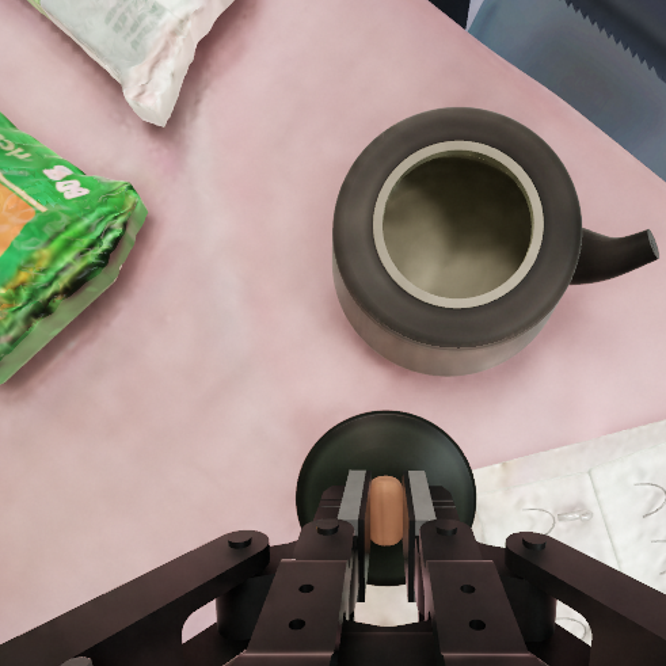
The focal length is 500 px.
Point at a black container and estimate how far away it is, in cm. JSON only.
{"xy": [463, 219], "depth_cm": 22.4}
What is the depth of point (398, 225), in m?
0.225
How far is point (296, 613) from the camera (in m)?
0.076
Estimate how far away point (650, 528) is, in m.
0.213
